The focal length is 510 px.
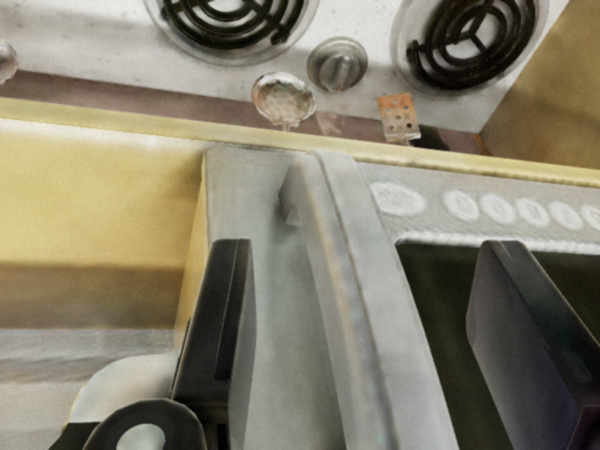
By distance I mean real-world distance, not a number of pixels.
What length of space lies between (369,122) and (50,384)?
36.3cm

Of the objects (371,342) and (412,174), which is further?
(412,174)

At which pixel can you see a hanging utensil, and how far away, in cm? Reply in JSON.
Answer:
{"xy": [292, 100], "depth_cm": 38.1}

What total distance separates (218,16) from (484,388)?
32.7 centimetres

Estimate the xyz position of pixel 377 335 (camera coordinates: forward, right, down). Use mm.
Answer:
(105, 16, 23)

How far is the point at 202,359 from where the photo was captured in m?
0.06

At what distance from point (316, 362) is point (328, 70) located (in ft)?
1.14

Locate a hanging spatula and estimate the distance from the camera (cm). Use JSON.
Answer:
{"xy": [406, 98], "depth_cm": 41.0}

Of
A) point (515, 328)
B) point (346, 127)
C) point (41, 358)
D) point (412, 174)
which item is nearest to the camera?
point (515, 328)

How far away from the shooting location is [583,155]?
40.8 centimetres

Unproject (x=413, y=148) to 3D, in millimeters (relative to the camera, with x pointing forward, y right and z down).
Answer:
(206, 46, -31)

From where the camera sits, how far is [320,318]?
0.14m

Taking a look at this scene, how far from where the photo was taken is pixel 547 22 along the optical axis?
0.45 metres

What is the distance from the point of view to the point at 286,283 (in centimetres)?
14.8

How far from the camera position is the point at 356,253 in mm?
118

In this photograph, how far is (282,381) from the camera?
0.13 m

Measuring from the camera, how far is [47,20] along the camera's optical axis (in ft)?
1.25

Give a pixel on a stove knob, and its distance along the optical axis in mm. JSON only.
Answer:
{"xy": [335, 75], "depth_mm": 437}

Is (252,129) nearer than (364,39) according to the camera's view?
Yes

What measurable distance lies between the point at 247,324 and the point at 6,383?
0.681 feet
